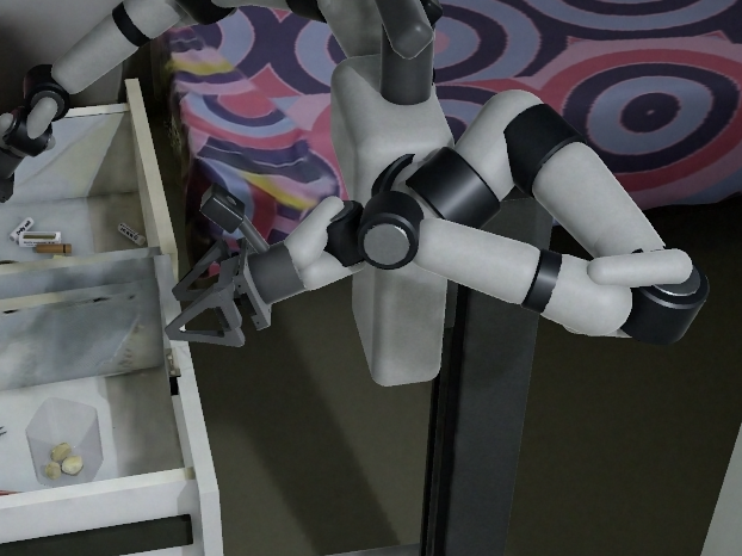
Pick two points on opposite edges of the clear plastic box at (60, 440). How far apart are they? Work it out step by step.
Physical size ≈ 9.2 cm
Opposite edges: (28, 445), (100, 436)
Size in the image = √((100 - 28)² + (445 - 436)²) = 73 px
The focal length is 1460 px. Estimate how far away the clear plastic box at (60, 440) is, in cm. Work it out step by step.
Depth = focal length × physical size / size in the image = 1460 × 9.2 / 73 = 184.0 cm
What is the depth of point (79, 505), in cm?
168.0
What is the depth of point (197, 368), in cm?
326.2
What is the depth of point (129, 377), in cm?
201.7
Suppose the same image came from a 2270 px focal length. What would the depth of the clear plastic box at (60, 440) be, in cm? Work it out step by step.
Depth = focal length × physical size / size in the image = 2270 × 9.2 / 73 = 286.1 cm
